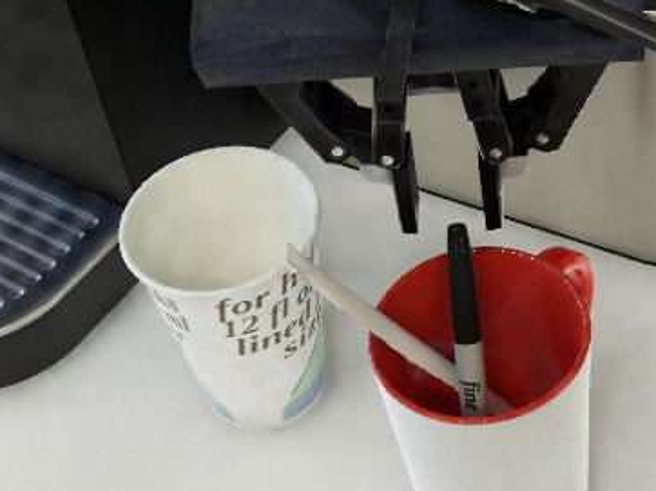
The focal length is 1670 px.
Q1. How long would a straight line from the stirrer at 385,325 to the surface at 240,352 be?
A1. about 91 mm

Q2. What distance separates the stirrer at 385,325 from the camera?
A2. about 673 mm

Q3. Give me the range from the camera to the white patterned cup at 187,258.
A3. about 783 mm

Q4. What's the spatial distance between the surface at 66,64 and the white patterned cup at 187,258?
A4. about 107 mm

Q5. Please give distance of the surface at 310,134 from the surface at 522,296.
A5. about 136 mm

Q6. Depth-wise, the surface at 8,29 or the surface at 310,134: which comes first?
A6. the surface at 310,134

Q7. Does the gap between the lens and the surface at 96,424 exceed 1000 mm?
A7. no

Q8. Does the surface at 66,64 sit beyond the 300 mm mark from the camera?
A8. yes

